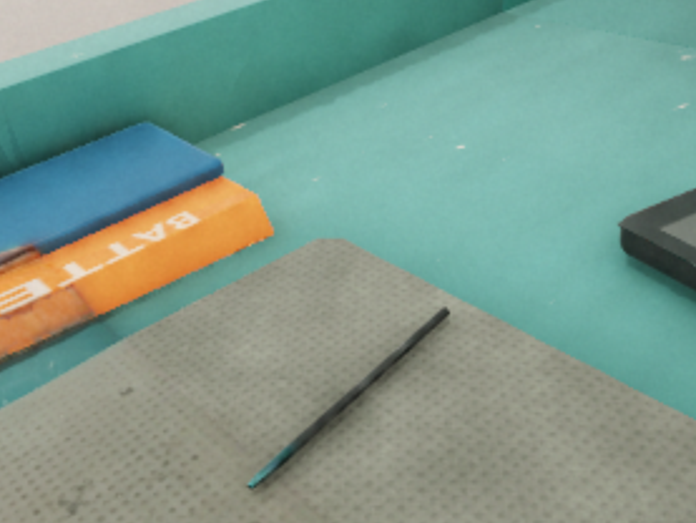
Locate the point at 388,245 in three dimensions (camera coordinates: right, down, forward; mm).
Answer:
(17, -5, 354)

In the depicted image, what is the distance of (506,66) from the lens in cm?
52.5

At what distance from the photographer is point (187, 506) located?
23.0 centimetres

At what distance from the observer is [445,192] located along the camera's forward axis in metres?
0.391

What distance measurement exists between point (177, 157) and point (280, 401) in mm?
171

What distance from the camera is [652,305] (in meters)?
0.300

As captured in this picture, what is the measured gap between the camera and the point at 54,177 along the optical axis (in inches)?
15.19

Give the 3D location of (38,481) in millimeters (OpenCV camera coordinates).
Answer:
(-106, 75, 244)

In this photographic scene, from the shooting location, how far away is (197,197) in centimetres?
37.1

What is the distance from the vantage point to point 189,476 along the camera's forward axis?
24.1 centimetres

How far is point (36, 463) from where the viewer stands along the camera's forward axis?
0.823 feet

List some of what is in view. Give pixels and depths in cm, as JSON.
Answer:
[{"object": "black pry stick", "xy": [322, 421], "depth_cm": 25.3}]
